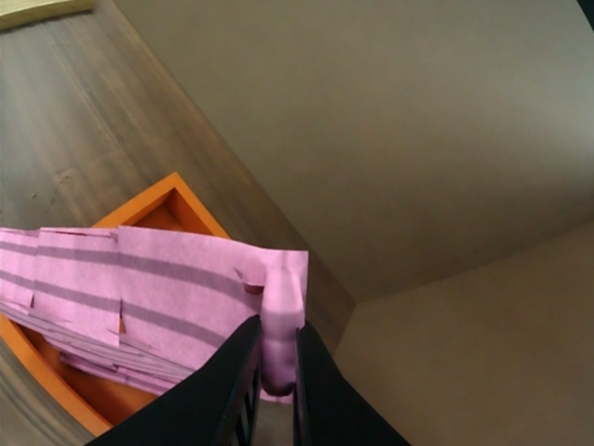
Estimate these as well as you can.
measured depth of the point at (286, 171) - 25.6 inches
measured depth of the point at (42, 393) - 10.0 inches
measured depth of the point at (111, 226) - 14.5 inches
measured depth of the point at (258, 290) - 3.6 inches
